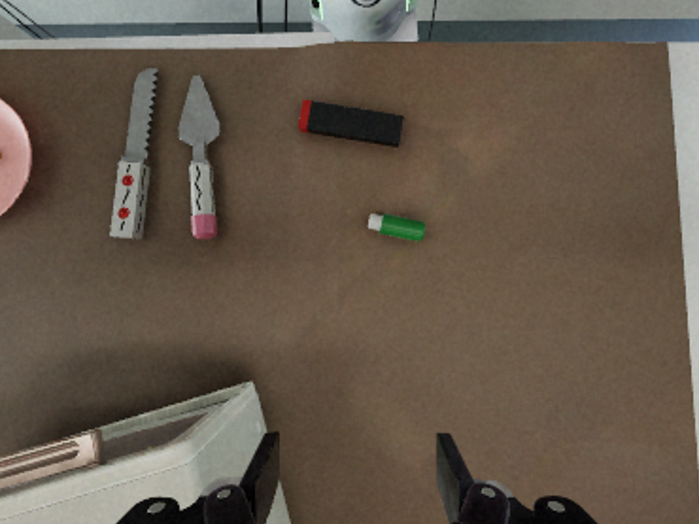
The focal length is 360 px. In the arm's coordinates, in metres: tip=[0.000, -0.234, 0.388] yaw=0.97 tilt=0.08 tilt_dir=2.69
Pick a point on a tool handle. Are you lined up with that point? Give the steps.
Tool handle: pixel (199, 182)
Where the gripper would land: (359, 333)
Error right in the image ~ -0.212 m
Error up in the image ~ 0.201 m
Image right, in the arm's axes = (cos(yaw), sin(yaw)) = (cos(0.97), sin(0.97)) = (0.565, 0.825)
Image up, in the arm's axes = (-sin(yaw), cos(yaw)) = (-0.825, 0.565)
Move = error right * image right + error up * image up = -0.212 * (0.565, 0.825) + 0.201 * (-0.825, 0.565) = (-0.286, -0.061) m
New position = tip + move = (0.000, -0.234) + (-0.286, -0.061) = (-0.286, -0.295) m
Distance to move = sqrt((-0.286)**2 + (-0.061)**2) = 0.292 m
Lined up (within 0.02 m)? 0.292 >= 0.02, so no
